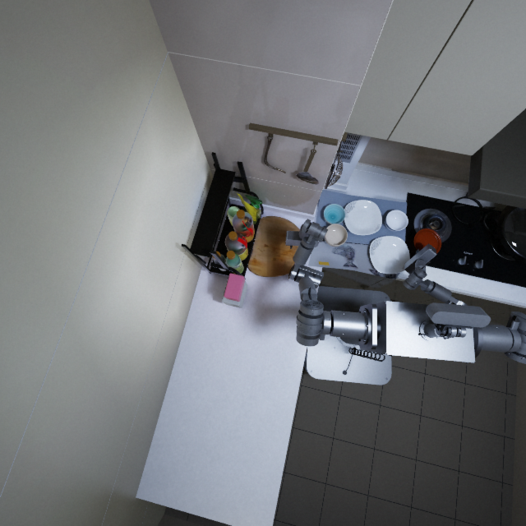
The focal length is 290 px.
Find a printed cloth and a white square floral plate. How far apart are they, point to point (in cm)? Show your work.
Printed cloth: at (344, 259), depth ≈ 162.4 cm
White square floral plate: at (369, 223), depth ≈ 166.1 cm
Gap across the image ≈ 25.4 cm
Depth gap = 166.1 - 162.4 = 3.7 cm
Total distance = √(gap across the image² + depth gap²) = √(25.4² + 3.7²) = 25.7 cm
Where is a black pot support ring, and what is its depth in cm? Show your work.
Pixel: (454, 205)
Opposite edges: (453, 202), (482, 217)
Apparent size = √((482 - 453)² + (217 - 202)²) = 33 px
Real size ≈ 17.3 cm
Distance from the camera = focal length · real size / apparent size = 290 · 17.3 / 33 = 152.0 cm
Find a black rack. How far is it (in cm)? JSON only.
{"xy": [206, 226], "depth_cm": 125.4}
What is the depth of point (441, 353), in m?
0.95
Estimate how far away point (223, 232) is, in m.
1.65
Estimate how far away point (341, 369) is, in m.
1.87
